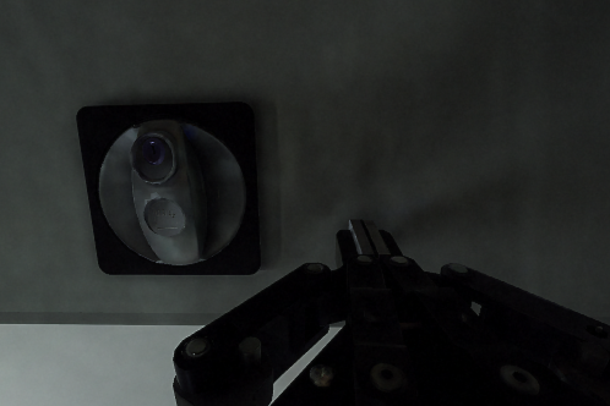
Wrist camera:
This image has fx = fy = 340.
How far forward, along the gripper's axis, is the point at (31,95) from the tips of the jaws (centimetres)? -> 1.8 cm.
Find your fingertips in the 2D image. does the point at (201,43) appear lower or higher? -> Higher.
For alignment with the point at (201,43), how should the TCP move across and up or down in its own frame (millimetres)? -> Left: 76 mm, up: 89 mm.
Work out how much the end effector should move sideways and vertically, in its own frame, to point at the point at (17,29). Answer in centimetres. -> Left: 16.3 cm, up: 9.5 cm.
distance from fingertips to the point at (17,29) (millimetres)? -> 190 mm.
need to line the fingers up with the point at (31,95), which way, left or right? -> Left.
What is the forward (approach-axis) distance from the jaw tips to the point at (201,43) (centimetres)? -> 1.9 cm.
